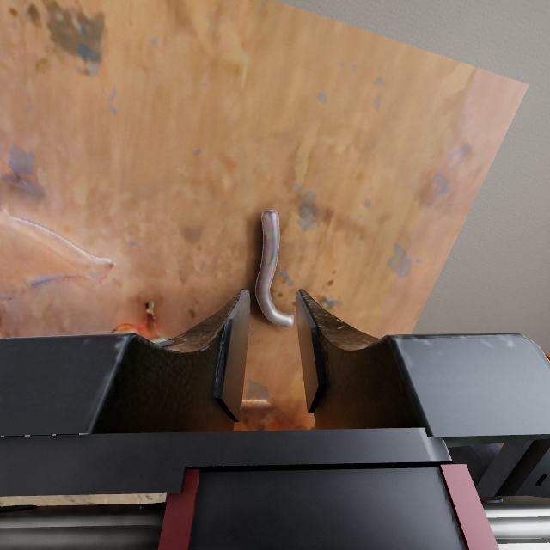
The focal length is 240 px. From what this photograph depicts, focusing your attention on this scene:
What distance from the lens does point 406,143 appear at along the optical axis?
14.3 cm

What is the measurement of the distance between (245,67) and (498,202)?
3.724 feet

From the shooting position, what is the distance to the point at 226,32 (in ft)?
0.410

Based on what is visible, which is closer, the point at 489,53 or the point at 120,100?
the point at 120,100

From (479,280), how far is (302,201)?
1.158 metres

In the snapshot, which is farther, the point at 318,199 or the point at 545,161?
the point at 545,161

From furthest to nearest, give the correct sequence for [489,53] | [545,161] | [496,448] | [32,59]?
[545,161] > [489,53] > [496,448] > [32,59]

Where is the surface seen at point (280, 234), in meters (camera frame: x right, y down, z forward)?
(0.004, -0.026, 0.157)

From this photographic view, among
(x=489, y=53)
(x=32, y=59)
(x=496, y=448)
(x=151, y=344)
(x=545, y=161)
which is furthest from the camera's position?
(x=545, y=161)

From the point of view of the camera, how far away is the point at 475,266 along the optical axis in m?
0.961

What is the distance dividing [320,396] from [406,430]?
70 millimetres

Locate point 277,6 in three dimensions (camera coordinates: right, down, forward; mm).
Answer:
(1, -135, 123)

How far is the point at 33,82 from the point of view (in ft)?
0.421

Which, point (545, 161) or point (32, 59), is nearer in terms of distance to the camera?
point (32, 59)

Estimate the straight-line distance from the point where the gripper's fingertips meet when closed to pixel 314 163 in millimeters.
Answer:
78

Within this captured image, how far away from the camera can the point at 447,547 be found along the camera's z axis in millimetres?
22

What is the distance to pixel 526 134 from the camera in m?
0.824

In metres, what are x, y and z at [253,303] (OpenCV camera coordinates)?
(-0.015, 0.020, 0.171)

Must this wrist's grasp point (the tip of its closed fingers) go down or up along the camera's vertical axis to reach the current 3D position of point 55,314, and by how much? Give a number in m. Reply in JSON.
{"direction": "down", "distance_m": 0.020}

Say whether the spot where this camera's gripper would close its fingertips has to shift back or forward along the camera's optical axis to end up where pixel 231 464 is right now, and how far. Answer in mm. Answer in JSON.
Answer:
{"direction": "back", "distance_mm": 118}

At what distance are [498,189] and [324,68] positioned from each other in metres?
1.092

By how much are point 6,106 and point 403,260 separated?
0.813 feet

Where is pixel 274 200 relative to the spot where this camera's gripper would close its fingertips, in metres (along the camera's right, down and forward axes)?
(0.002, -0.054, 0.008)

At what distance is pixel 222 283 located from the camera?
16.5 cm

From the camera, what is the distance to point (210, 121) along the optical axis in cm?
13.7

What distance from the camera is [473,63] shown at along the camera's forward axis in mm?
758
